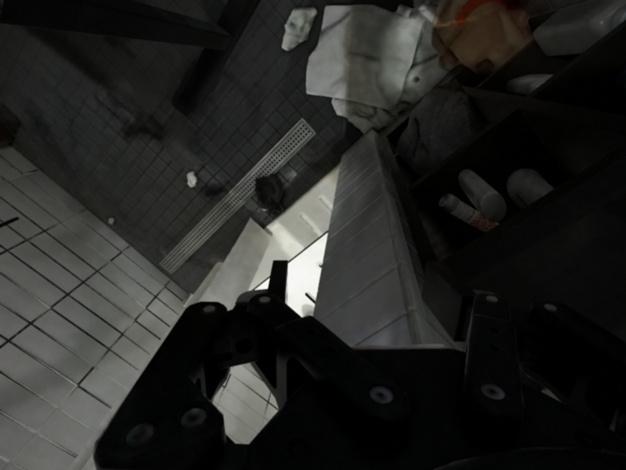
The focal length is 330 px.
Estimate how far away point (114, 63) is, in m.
1.145
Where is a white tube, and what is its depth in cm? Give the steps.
Location: (482, 196)
Endpoints: (473, 203), (490, 186)
Span in the image = sqrt((490 - 473)^2 + (203 - 186)^2) = 24 px
Real span: about 3.2 cm
Depth = focal length * real span / span in the image = 330 * 3.2 / 24 = 44.0 cm
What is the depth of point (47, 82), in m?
1.200
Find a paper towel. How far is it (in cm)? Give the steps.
Location: (347, 63)
Endpoints: (317, 43), (410, 68)
Span in the image = sqrt((410 - 317)^2 + (68 - 43)^2) = 96 px
Real span: about 28.9 cm
Depth = focal length * real span / span in the image = 330 * 28.9 / 96 = 99.3 cm
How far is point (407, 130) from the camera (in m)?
0.719
